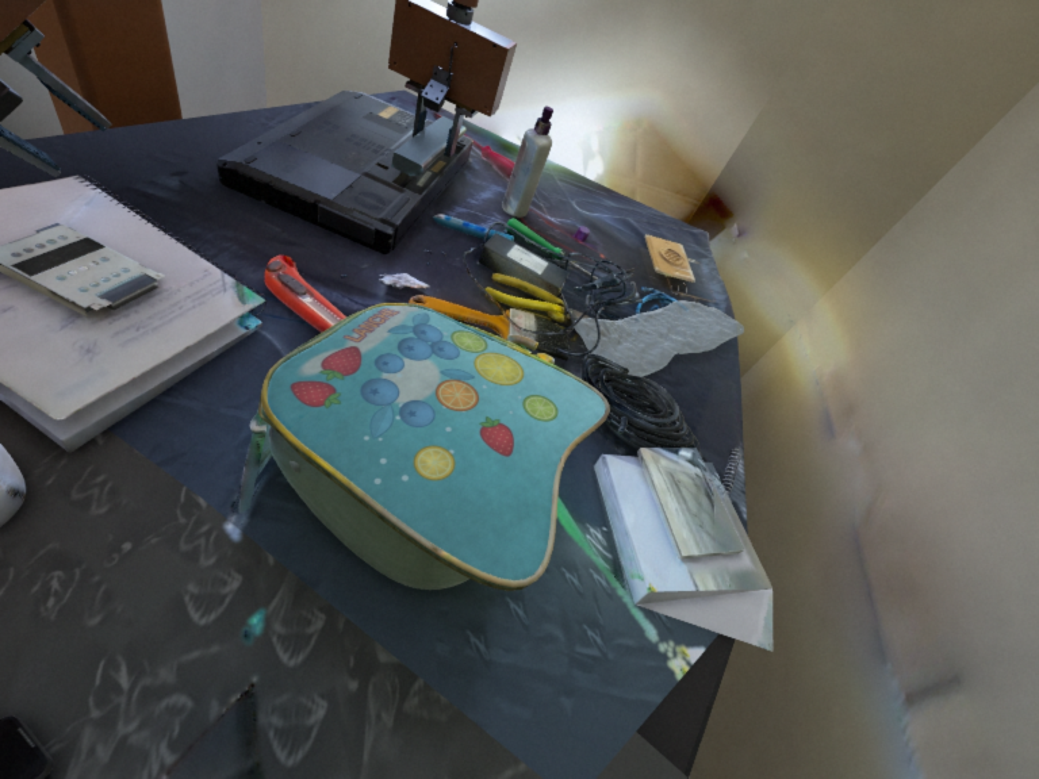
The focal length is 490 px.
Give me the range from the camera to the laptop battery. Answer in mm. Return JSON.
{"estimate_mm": 685}
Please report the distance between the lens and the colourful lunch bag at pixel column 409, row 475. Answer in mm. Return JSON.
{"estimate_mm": 313}
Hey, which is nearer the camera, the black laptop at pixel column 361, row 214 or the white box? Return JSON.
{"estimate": "white box"}
